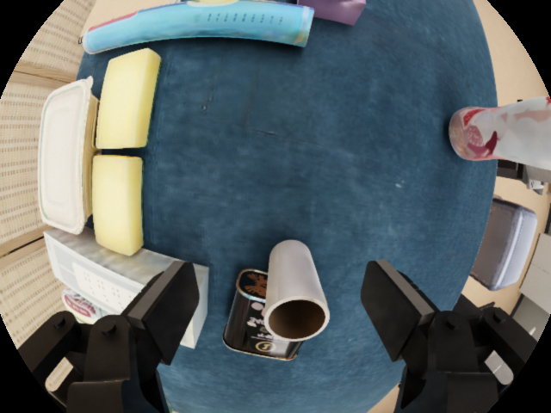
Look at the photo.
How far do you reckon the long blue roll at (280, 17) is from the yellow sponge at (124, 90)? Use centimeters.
16.8 cm
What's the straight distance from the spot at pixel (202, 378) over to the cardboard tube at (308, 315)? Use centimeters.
33.4 cm
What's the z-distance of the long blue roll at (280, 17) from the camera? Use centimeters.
12.5 cm
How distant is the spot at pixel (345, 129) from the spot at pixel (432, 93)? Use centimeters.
14.2 cm
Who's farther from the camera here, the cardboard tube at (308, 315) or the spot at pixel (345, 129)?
The spot at pixel (345, 129)
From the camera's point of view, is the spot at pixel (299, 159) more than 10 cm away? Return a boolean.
True
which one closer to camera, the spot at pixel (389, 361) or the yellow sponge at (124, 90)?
The yellow sponge at (124, 90)
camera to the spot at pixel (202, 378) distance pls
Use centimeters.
28.5 cm
